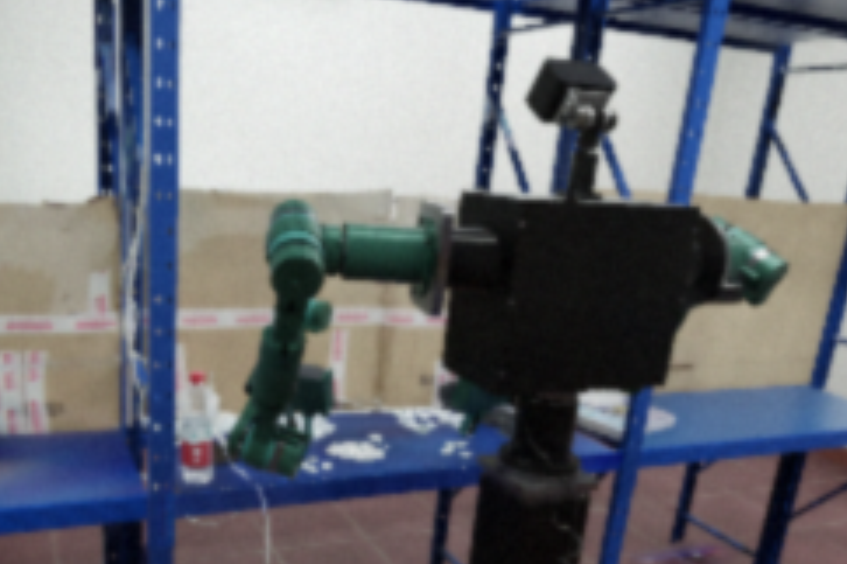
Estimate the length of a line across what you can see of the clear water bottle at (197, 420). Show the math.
Real size ~ 20.1 cm
Endpoints: (197, 385), (197, 482)
Apparent size = 482 - 385 = 97 px
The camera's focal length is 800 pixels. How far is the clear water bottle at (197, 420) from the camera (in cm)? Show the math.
Depth = focal length * real size / apparent size = 800 * 20.1 / 97 = 165.8 cm
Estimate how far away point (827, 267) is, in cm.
264.5
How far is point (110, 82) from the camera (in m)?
2.01
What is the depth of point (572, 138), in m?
2.12
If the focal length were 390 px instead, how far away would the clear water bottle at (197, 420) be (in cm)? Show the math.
Depth = focal length * real size / apparent size = 390 * 20.1 / 97 = 80.8 cm
